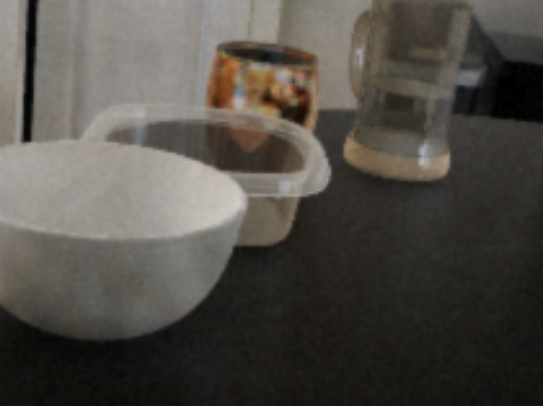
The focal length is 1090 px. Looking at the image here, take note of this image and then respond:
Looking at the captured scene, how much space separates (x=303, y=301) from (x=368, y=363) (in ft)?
0.273

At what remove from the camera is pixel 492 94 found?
8.743 feet

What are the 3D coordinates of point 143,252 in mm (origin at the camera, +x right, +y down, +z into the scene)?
(-64, 25, 539)

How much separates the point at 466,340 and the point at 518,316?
0.198ft

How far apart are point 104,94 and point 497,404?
72.58 inches

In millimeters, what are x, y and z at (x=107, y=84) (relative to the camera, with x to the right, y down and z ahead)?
(-350, -253, 2327)

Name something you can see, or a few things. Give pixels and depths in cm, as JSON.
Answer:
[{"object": "copper mug", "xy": [265, 78], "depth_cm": 86.4}, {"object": "clear mug", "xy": [409, 71], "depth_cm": 92.1}, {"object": "white bowl", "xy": [138, 272], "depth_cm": 54.4}]

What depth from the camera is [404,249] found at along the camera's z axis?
2.602ft

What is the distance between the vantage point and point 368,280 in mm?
729

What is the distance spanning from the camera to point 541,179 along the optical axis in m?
1.008

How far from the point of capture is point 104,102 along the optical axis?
2.340 m

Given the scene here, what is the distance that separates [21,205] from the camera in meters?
0.657

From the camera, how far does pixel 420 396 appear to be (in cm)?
58.5

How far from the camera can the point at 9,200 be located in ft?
2.130

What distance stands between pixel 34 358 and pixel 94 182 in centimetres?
14.4
